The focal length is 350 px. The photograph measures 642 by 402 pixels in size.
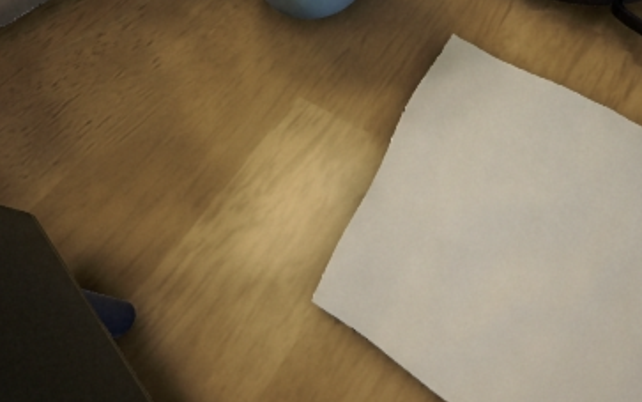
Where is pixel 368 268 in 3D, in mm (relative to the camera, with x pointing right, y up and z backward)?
(20, -26, -132)

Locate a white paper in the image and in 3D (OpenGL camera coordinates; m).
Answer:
(586, 351), at (0.093, -0.053, -0.103)

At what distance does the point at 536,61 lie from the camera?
0.516ft

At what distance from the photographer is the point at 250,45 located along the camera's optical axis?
0.646 ft

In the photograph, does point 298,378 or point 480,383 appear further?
point 298,378

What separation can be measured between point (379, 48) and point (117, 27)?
139 mm

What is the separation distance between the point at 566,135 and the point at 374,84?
9.2cm

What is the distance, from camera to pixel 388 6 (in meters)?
0.190

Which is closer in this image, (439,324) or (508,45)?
(439,324)

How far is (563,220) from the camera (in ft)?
0.393

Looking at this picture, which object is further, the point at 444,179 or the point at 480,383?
the point at 444,179

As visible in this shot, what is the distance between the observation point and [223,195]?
6.52 inches

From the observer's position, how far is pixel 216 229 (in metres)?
0.160

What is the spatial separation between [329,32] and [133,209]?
12.5 cm

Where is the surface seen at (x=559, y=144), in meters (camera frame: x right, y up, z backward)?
(0.104, 0.025, -0.131)

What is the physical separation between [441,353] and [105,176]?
0.161 metres

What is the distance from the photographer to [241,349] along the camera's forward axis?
139 millimetres

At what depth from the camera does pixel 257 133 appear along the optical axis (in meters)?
0.175
